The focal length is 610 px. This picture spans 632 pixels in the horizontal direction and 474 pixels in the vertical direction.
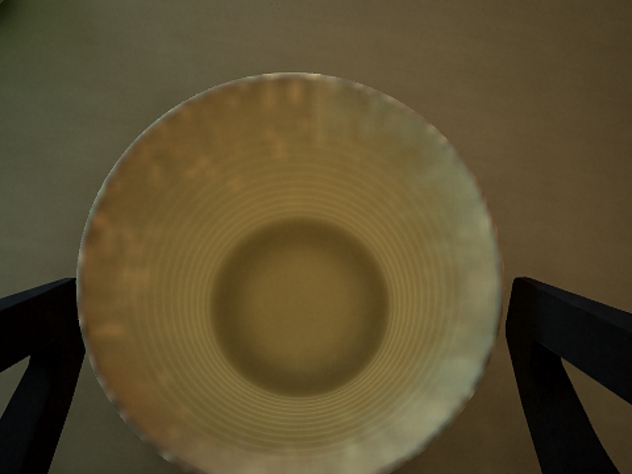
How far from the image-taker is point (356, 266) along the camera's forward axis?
193 millimetres

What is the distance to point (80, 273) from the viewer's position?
110 millimetres

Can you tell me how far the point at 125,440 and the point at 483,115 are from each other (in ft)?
0.51

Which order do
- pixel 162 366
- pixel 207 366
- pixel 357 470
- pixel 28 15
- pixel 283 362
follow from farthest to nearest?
pixel 28 15, pixel 283 362, pixel 207 366, pixel 162 366, pixel 357 470

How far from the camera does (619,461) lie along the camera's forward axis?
0.612 ft

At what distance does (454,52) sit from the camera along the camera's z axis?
21.2 cm

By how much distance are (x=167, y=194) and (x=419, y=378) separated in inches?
2.65

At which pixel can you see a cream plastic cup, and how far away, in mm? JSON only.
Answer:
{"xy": [311, 256], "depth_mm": 195}

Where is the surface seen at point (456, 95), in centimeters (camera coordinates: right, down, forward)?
(4.8, -4.8, 20.9)

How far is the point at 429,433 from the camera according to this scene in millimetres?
105

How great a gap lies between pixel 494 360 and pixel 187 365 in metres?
0.10

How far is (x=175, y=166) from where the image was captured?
0.13 m

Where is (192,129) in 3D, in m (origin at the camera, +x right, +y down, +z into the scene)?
(-0.025, -0.022, 0.123)

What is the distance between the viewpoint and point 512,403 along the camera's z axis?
19.0cm

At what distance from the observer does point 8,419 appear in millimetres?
108

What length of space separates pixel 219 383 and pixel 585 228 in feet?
0.42

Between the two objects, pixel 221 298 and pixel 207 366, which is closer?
pixel 207 366

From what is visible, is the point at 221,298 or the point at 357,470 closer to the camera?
the point at 357,470
